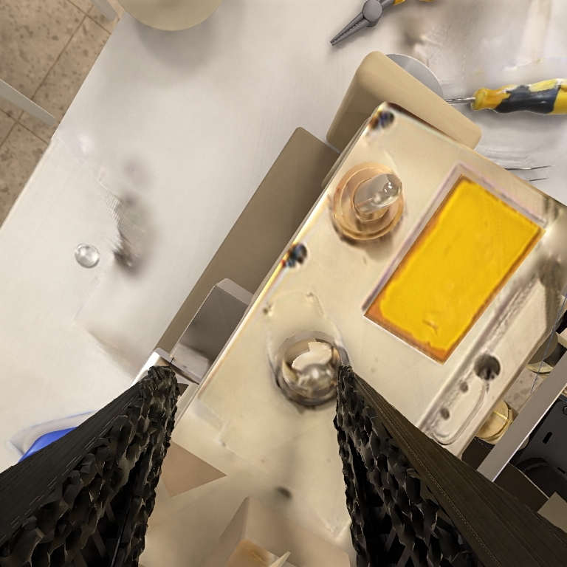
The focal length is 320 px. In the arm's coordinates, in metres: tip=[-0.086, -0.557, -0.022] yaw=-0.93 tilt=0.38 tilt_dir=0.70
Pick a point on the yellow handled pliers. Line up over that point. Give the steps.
Yellow handled pliers: at (368, 16)
Where the gripper would land: (259, 359)
Error right in the image ≈ 0.085 m
Error up in the image ≈ 0.261 m
Image right, in the arm's axes = (cos(yaw), sin(yaw)) = (cos(-0.93), sin(-0.93)) = (0.598, -0.802)
Image up, in the arm's axes = (-sin(yaw), cos(yaw)) = (0.802, 0.598)
Move = error right × image right + error up × image up = 0.085 × (0.598, -0.802) + 0.261 × (0.802, 0.598) = (0.260, 0.088) m
Goal = tip + move = (-0.086, -0.557) + (0.260, 0.088) = (0.174, -0.469) m
Distance to move = √(0.260² + 0.088²) = 0.274 m
Lined up before moving (within 0.02 m)? 0.274 ≥ 0.02, so no
